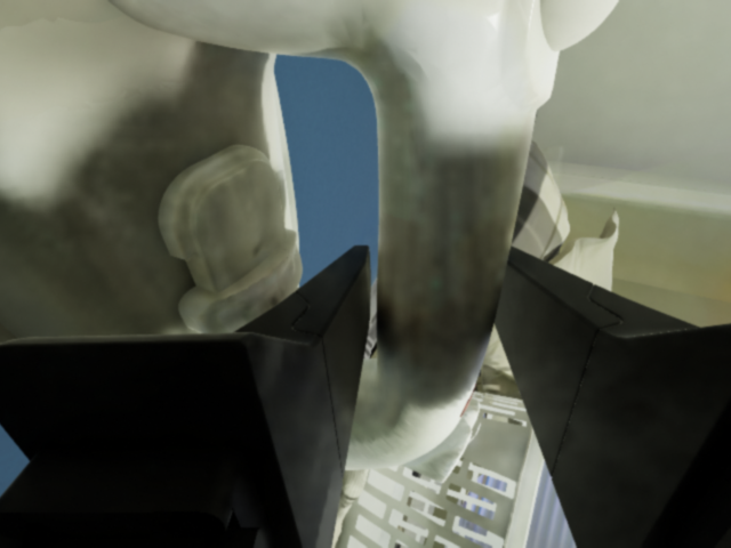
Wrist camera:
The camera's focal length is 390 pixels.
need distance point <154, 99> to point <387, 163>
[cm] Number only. 5.1
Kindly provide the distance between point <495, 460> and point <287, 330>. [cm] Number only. 53.0
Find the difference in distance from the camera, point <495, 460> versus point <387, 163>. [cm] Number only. 44.0
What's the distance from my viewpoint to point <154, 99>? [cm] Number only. 7.9
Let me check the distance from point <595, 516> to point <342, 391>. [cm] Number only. 4.7
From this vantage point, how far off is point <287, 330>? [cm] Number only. 6.2
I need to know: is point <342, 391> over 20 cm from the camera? no
